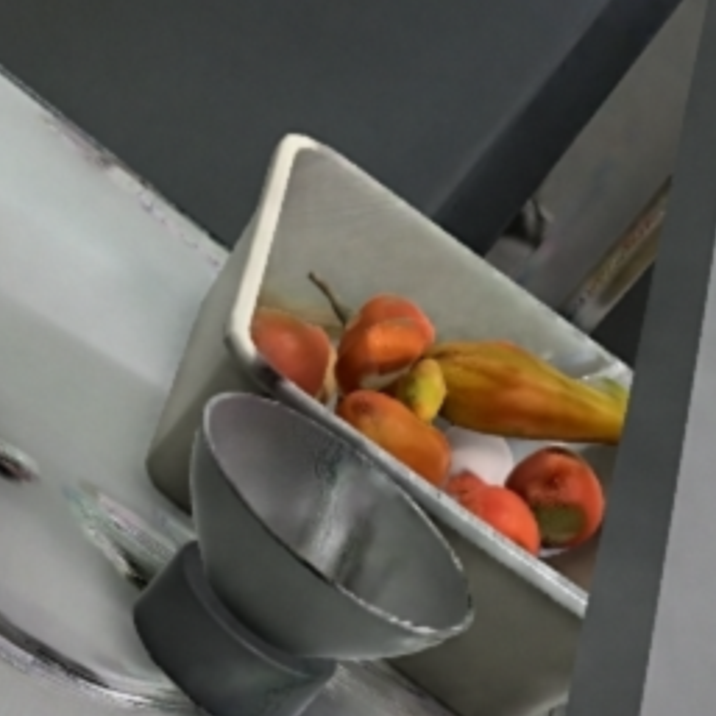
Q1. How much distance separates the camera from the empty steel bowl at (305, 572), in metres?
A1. about 2.0 m

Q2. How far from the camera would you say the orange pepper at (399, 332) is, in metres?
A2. about 2.4 m

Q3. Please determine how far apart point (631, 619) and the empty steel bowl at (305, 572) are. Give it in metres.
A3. about 0.9 m

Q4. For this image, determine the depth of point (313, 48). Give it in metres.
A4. about 3.8 m

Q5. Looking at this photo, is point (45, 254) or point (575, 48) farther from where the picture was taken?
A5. point (575, 48)

